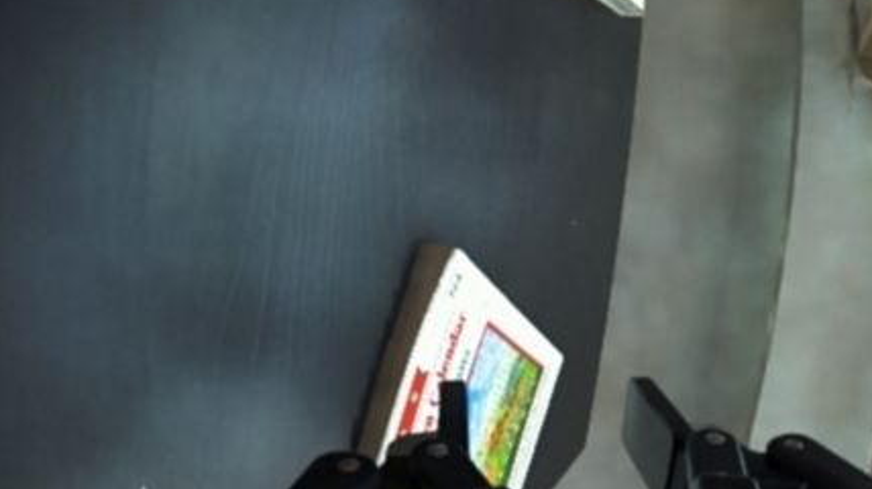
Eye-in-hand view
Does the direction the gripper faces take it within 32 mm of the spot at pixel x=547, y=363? No.
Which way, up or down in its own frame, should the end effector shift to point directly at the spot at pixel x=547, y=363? Down.
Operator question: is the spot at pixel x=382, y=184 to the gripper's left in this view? Yes.
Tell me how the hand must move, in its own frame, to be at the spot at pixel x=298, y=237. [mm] 70 mm left; 49 mm up; 13 mm forward.
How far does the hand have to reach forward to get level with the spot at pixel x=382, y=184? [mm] Around 49 mm.
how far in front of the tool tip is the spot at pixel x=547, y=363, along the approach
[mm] Around 181 mm.
